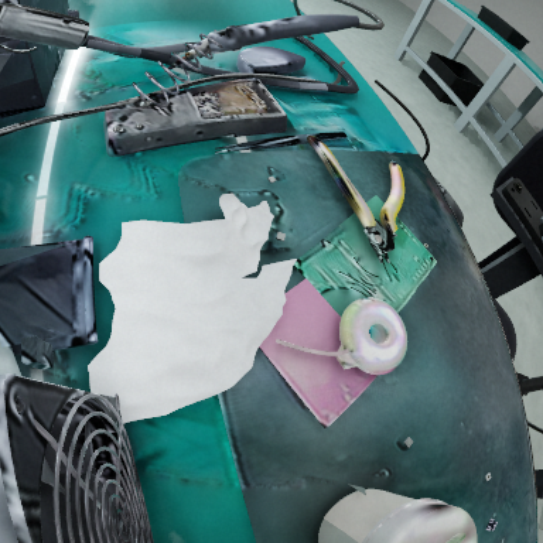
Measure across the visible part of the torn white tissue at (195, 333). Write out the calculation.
Real size ~ 10.6 cm
Edges: (164, 222), (213, 395)
Size in the image = sqrt((213 - 164)**2 + (395 - 222)**2) = 180 px
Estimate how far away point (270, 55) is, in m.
0.30
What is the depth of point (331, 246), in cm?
22.1
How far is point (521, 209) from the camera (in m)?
0.28
